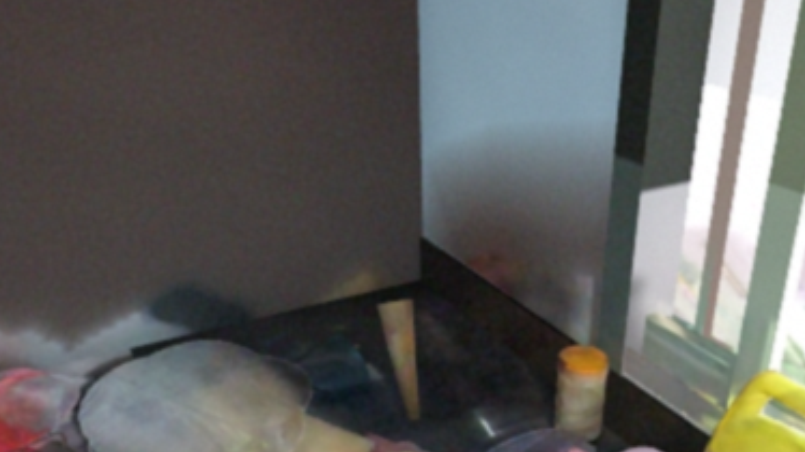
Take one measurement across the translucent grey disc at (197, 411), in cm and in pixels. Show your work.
Actual size: about 31.0 cm
Endpoints: (80, 411), (305, 411)
Size in pixels = 305 - 80 = 225 px
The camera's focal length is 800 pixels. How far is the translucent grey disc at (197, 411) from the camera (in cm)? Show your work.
Depth = focal length * actual size / size in pixels = 800 * 31.0 / 225 = 110.2 cm
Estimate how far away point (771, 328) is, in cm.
88.5
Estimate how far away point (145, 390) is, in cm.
111.5
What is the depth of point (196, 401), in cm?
108.7
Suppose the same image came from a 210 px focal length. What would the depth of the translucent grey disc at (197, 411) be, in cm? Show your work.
Depth = focal length * actual size / size in pixels = 210 * 31.0 / 225 = 28.9 cm
